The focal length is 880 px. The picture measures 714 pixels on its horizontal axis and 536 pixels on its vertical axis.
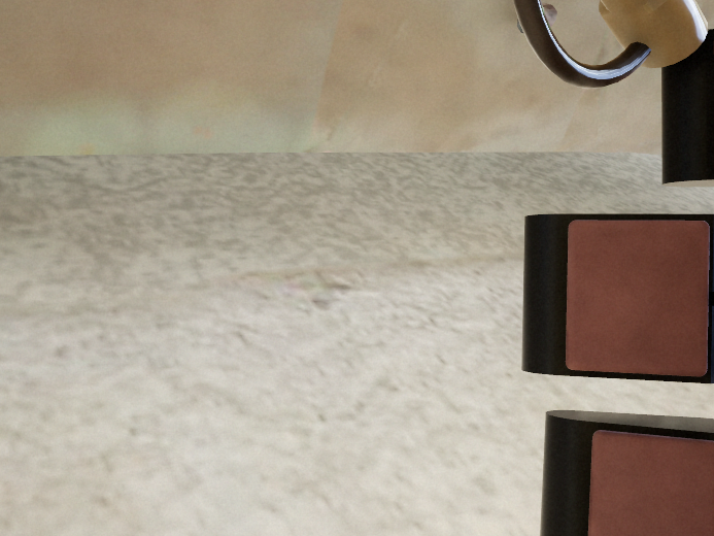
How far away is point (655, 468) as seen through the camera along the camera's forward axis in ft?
0.427

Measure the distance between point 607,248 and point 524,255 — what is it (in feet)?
0.050

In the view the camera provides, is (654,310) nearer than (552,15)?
Yes

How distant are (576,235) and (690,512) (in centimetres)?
4.4

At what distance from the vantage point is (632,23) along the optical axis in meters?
0.143

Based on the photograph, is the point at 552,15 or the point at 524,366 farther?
the point at 552,15

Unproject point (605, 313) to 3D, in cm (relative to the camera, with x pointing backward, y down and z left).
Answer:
(-13.7, 0.7, -3.8)

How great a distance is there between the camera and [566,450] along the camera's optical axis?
0.137 m

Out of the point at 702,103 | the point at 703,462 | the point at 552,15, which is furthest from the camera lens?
the point at 552,15

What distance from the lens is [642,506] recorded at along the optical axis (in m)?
0.131

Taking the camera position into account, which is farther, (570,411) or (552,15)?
(552,15)

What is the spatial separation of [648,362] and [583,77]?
0.146 ft

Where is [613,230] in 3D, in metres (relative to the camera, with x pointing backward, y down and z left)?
(-0.137, -0.006, -0.040)

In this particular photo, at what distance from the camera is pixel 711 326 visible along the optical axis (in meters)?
0.135

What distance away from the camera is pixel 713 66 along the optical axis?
0.499 feet

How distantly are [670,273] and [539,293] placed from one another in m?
0.020

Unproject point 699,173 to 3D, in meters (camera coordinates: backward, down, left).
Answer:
(-0.153, -0.016, -0.059)

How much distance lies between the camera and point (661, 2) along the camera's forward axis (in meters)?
0.140

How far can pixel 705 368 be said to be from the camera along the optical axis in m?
0.133

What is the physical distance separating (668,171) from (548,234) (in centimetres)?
3.1

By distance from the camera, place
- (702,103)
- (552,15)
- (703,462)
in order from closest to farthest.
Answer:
(703,462) → (702,103) → (552,15)

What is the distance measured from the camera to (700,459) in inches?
5.06
